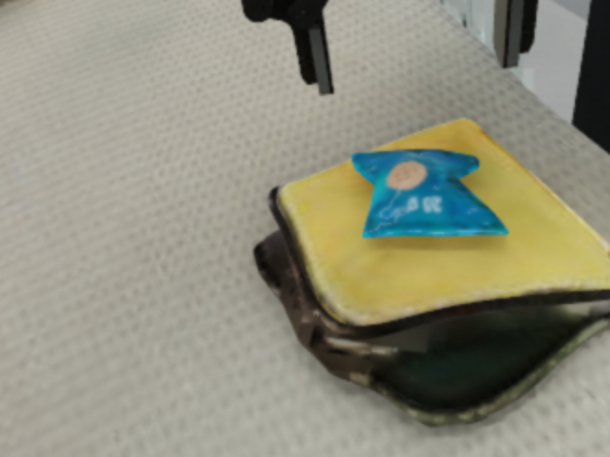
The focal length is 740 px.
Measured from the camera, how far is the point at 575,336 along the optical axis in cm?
35.7

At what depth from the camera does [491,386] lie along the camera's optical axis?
34.3cm

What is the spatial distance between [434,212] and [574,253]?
0.07m

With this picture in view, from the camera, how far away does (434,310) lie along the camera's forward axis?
13.71 inches

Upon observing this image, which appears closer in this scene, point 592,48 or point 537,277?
point 537,277

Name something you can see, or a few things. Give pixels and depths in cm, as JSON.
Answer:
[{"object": "small blue snack packet", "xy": [435, 207], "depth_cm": 37.3}]

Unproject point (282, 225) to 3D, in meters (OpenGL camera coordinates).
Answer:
(-0.012, 0.001, -0.408)

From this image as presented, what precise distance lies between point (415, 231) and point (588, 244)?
0.303ft

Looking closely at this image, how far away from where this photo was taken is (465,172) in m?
0.41

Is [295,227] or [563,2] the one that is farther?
[563,2]

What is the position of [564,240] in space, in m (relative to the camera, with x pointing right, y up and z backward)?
(0.134, -0.006, -0.385)

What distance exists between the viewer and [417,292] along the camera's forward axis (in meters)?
0.36

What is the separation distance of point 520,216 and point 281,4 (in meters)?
0.18

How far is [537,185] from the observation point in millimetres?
413

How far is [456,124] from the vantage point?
18.13 inches

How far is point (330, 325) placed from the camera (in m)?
0.35

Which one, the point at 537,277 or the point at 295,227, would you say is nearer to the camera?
the point at 537,277

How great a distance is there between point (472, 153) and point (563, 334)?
4.84 inches
